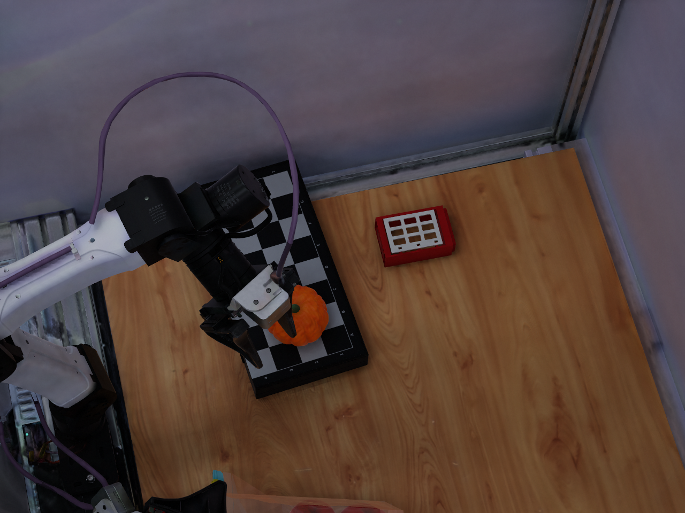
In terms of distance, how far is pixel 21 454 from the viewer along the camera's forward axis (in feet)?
6.752

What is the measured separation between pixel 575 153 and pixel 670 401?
15.35 inches

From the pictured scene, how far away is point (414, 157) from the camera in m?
2.316

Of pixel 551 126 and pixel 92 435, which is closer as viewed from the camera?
pixel 92 435

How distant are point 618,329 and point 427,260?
0.280 meters

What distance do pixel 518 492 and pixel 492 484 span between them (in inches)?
1.37

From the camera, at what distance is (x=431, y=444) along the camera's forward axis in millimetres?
2081

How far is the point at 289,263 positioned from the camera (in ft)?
7.042

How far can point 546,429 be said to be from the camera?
2.094m

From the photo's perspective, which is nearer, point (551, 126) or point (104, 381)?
point (104, 381)

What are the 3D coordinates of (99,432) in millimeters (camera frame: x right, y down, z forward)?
(-317, 230, 2055)

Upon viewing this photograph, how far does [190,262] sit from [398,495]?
497 mm

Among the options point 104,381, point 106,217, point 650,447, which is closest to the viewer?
point 106,217

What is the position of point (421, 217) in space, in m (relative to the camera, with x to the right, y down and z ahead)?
(0.111, -0.054, 2.202)

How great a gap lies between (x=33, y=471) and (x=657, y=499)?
32.06 inches

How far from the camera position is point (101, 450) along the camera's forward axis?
2048 millimetres

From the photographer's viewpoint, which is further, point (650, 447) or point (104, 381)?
point (650, 447)

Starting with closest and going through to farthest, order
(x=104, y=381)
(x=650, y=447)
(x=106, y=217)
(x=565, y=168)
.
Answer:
(x=106, y=217), (x=104, y=381), (x=650, y=447), (x=565, y=168)

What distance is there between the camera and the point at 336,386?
83.18 inches

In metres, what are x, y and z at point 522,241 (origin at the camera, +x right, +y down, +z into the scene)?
(0.253, -0.021, 2.213)

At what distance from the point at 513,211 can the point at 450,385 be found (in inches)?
11.06

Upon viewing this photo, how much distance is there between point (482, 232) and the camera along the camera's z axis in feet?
7.274

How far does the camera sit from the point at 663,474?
207.1cm
